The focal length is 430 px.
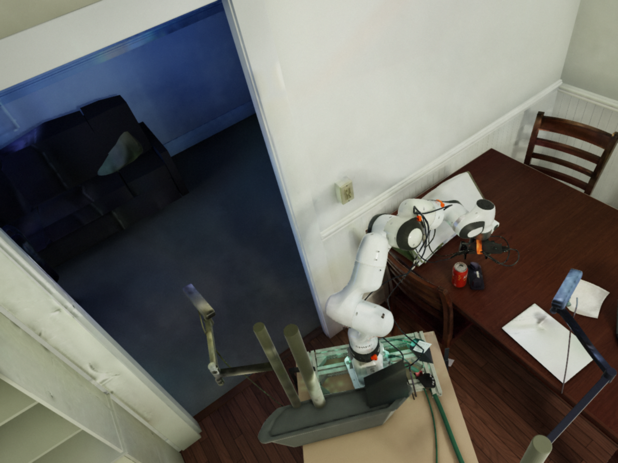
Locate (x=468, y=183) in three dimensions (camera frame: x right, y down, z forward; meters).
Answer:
(0.824, -0.251, 2.232)

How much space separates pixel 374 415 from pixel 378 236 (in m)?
0.63

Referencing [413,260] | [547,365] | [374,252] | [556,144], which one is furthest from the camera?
[556,144]

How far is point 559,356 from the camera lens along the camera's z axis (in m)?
1.71

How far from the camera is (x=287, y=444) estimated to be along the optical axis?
1.59 meters

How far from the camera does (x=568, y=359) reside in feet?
5.55

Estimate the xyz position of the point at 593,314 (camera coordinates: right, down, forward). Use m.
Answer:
(1.186, 0.347, 1.795)

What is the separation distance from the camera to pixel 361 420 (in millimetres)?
1541

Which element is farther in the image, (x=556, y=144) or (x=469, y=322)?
(x=556, y=144)

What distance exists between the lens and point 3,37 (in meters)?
1.06

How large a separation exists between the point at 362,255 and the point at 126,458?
1265mm

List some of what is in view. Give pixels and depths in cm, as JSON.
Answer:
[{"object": "red soda can", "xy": [458, 282], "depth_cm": 196.6}, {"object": "dark grey tray", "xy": [301, 422], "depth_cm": 153.3}, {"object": "light switch box", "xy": [342, 188], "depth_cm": 200.6}, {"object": "white rectangular mat", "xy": [547, 352], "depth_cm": 172.3}, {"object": "chair", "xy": [571, 131], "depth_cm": 240.7}]

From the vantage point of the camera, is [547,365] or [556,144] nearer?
[547,365]

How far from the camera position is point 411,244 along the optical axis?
1465mm

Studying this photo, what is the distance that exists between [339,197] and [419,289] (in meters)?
0.57

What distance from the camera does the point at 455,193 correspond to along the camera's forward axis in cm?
221.2

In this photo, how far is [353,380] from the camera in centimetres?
172.4

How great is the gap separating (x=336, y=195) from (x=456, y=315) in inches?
35.79
